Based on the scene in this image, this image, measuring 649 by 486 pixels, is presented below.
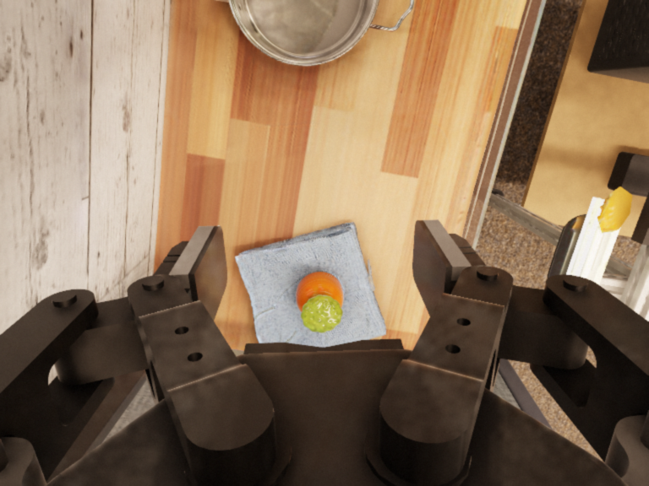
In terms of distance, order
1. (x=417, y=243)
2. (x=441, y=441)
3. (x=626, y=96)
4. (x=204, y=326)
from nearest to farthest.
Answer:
1. (x=441, y=441)
2. (x=204, y=326)
3. (x=417, y=243)
4. (x=626, y=96)

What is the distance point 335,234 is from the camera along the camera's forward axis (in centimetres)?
36.6

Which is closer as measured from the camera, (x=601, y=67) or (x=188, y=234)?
(x=188, y=234)

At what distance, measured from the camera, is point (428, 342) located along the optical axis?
0.08 meters

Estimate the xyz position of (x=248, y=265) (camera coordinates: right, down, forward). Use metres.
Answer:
(-0.060, 0.018, 0.370)

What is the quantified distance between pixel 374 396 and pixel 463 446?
0.064 feet

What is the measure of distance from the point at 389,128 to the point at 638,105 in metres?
0.56

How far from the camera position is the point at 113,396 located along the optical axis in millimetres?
240

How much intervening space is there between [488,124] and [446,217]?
0.08 m

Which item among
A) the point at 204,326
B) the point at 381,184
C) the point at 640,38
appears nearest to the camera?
the point at 204,326

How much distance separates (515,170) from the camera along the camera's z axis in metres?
0.90

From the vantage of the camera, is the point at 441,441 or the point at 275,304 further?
the point at 275,304

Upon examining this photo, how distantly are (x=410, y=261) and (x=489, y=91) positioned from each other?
143 mm

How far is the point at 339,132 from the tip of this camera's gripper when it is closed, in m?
0.21

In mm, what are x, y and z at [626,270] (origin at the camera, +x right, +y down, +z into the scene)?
(301, 27, 467)

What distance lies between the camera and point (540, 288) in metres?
0.97

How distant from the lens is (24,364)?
85mm

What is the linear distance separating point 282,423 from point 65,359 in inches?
2.41

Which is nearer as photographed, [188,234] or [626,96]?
[188,234]

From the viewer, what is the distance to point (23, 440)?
0.08 metres

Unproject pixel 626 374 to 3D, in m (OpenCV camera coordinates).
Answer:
(0.054, 0.024, 0.085)

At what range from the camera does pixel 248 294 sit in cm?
39.1

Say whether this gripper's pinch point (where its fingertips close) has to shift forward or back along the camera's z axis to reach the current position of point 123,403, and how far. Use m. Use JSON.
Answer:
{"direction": "forward", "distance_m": 0.083}

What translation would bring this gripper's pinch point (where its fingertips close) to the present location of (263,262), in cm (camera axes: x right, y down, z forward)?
(-4.7, 1.3, 21.3)

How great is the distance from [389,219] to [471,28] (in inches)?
5.91

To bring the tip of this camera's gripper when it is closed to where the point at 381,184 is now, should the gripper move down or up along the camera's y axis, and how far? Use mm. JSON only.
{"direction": "up", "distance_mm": 48}

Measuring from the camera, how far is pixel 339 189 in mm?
366
